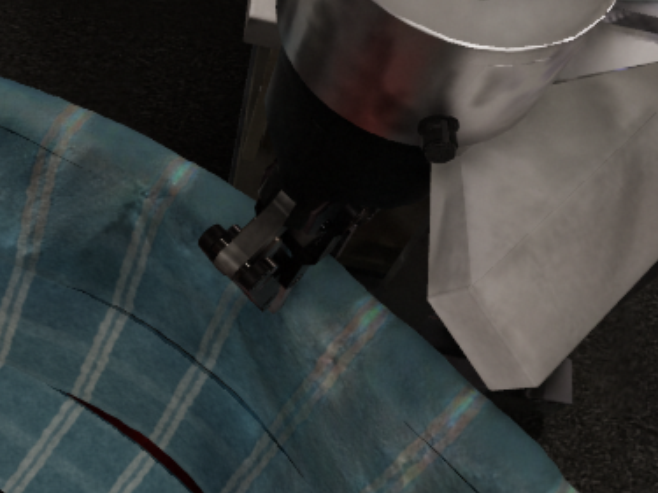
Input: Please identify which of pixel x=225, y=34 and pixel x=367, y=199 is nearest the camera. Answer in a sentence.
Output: Pixel x=367, y=199 is nearer.
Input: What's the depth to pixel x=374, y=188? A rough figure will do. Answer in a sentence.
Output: Pixel x=374, y=188 sits about 31 centimeters away.
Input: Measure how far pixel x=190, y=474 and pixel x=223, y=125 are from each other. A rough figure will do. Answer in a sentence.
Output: That's roughly 109 centimeters.
